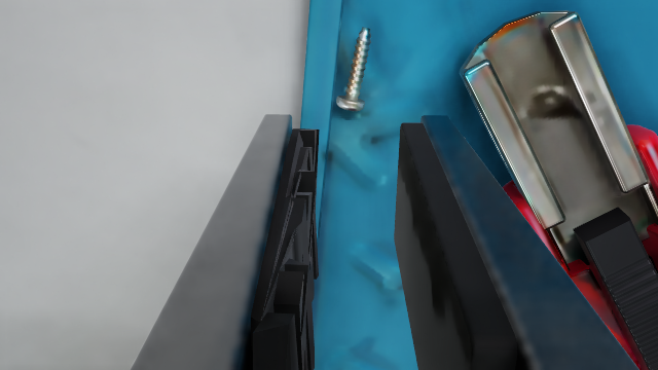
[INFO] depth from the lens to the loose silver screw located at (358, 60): 10 cm.
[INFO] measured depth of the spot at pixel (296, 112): 11 cm.
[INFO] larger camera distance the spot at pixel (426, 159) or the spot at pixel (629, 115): The spot at pixel (629, 115).
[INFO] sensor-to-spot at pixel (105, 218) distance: 12 cm.
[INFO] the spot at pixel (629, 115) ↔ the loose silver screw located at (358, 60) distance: 5 cm.
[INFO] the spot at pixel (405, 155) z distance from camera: 8 cm.
